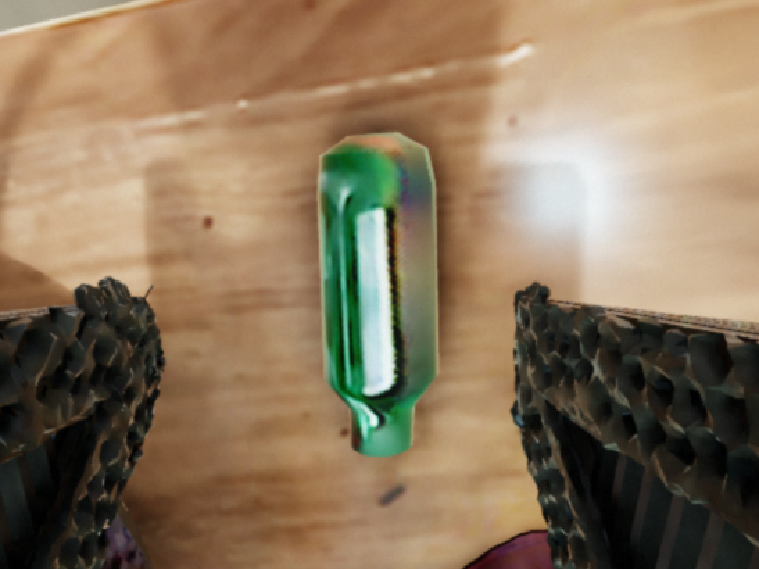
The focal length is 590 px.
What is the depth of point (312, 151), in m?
0.145
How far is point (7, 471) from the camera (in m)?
0.062
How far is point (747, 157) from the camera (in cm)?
12.8
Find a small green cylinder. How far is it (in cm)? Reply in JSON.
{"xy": [387, 319], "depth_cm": 12.6}
